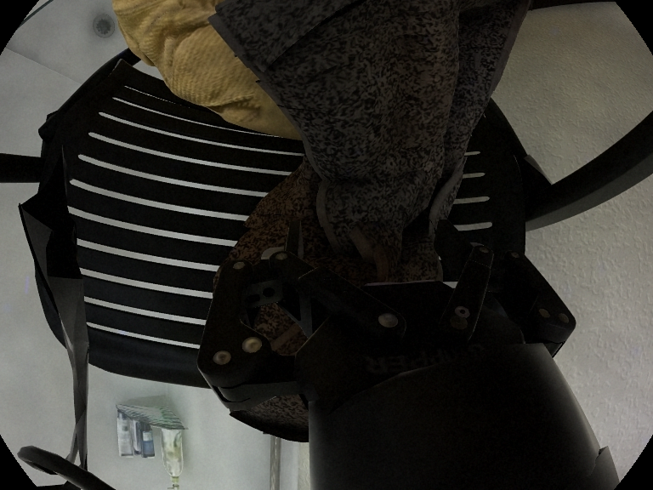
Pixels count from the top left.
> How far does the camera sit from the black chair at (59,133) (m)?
roughly 0.136 m
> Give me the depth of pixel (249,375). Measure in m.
roughly 0.068 m
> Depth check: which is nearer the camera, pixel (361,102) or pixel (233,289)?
pixel (233,289)
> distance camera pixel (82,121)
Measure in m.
roughly 0.152 m
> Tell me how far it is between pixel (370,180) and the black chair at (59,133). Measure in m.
roughly 0.291 m
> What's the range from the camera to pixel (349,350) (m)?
roughly 0.072 m
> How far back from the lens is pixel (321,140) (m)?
roughly 0.147 m
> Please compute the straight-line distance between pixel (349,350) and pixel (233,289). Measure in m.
roughly 0.048 m
